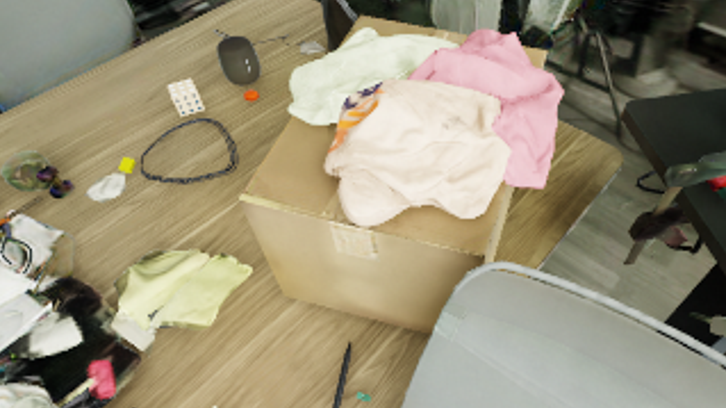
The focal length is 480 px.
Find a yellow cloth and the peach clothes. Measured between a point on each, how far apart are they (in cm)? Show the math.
Yellow cloth: pixel (162, 279), depth ≈ 81.9 cm
Peach clothes: pixel (381, 162), depth ≈ 61.3 cm
Gap in the image plane ≈ 42.3 cm
Depth gap = 81.9 − 61.3 = 20.6 cm
Distance = √(gap in the image plane² + depth gap²) = √(42.3² + 20.6²) = 47.0 cm
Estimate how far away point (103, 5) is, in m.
1.41
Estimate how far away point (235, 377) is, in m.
0.77
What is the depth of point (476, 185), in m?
0.63
